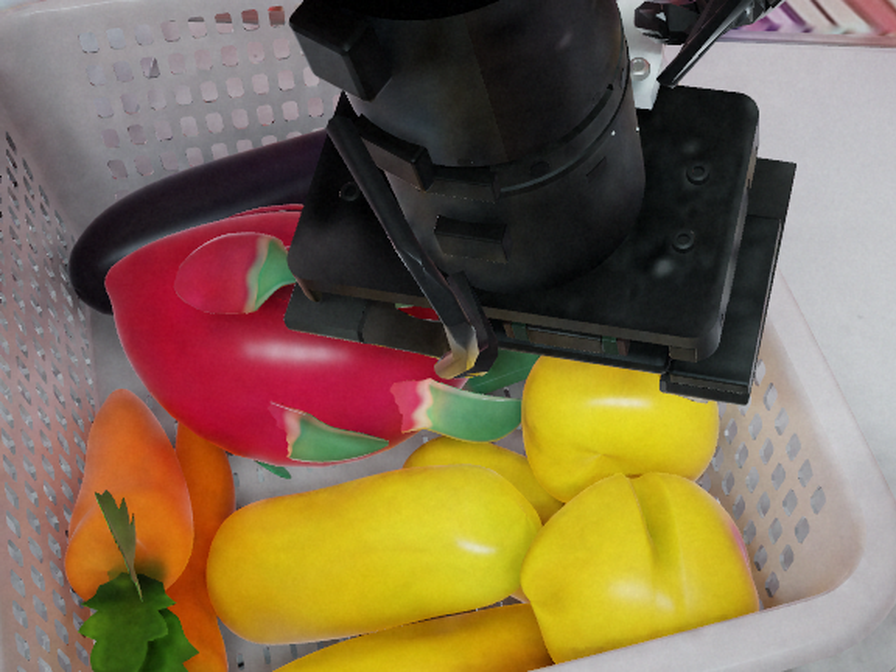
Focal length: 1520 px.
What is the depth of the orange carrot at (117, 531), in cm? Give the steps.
Physical size ≈ 3.7 cm
Opposite edges: (68, 533), (192, 528)
Size in pixels = √((192 - 68)² + (533 - 528)²) = 124 px
Distance from the camera = focal length · physical size / size in pixels = 1520 · 3.7 / 124 = 45.4 cm
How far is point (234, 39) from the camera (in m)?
0.61
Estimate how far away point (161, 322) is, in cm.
50.4
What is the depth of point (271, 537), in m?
0.48
